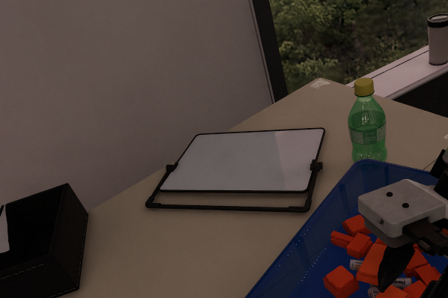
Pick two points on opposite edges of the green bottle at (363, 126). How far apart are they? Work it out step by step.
Real span ~ 5.7 cm
Edge pixels: (348, 127), (385, 125)
Apparent span = sqrt((385 - 348)**2 + (127 - 125)**2) = 37 px
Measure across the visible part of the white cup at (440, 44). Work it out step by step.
Real span ~ 18.5 cm
Edge pixels: (440, 13), (440, 65)
Apparent span = 65 - 13 = 52 px
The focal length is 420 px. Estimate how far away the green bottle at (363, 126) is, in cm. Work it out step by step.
Distance = focal length * real span / apparent span = 420 * 5.7 / 37 = 64.7 cm
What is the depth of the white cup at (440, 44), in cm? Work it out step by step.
Distance = focal length * real span / apparent span = 420 * 18.5 / 52 = 149.4 cm
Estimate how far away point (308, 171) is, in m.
0.74
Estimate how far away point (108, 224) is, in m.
0.77
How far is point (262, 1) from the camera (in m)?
1.11
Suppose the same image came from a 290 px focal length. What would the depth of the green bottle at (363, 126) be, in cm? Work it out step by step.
Distance = focal length * real span / apparent span = 290 * 5.7 / 37 = 44.7 cm
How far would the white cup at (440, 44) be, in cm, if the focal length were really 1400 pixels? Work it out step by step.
Distance = focal length * real span / apparent span = 1400 * 18.5 / 52 = 498.1 cm
